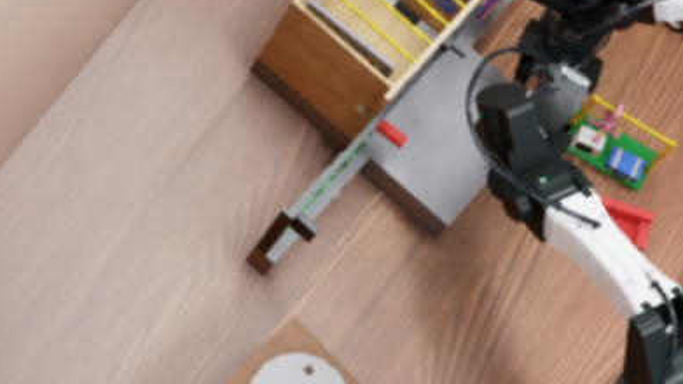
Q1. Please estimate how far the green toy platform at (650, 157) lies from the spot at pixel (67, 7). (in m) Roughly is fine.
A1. 0.9 m.

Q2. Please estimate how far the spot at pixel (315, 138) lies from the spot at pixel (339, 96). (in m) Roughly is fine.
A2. 0.1 m.

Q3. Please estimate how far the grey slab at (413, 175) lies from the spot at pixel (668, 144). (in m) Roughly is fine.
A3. 0.3 m.

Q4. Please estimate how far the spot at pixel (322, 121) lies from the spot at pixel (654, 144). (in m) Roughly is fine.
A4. 0.4 m.

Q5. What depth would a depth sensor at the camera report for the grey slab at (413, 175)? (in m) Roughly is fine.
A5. 3.9 m.

